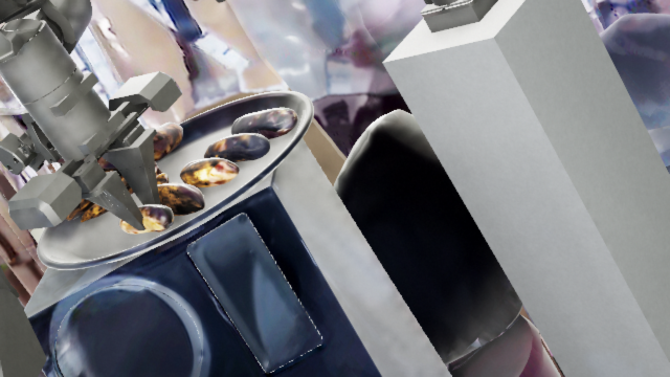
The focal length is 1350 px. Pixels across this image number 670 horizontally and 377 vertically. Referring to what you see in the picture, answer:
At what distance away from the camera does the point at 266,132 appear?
128.8 centimetres

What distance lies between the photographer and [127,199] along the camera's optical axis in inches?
46.25

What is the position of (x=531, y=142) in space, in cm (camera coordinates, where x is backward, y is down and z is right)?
(-127.4, -4.3, 18.5)

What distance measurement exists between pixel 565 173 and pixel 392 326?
0.824 ft

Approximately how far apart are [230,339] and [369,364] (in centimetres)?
13.3

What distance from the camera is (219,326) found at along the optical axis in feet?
4.099

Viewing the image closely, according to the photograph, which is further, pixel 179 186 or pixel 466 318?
pixel 466 318

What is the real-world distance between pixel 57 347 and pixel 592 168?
0.534m

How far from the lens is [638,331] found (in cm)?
135.8

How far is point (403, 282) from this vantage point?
5.213 ft

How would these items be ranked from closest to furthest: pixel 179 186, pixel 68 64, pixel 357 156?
pixel 68 64 → pixel 179 186 → pixel 357 156

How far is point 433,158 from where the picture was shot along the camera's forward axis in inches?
61.09

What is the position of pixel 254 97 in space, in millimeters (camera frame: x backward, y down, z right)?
(-1392, -94, -83)

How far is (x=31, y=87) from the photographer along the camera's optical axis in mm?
1121

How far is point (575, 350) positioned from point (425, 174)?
0.869 feet

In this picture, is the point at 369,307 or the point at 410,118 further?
the point at 410,118

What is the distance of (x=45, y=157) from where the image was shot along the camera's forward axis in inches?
46.33

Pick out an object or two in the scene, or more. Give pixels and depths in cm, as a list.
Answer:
- curved elongated food (160, 223): 118.4 cm
- elongated blotchy food (220, 148): 128.4 cm
- elongated brown food (204, 170): 124.5 cm
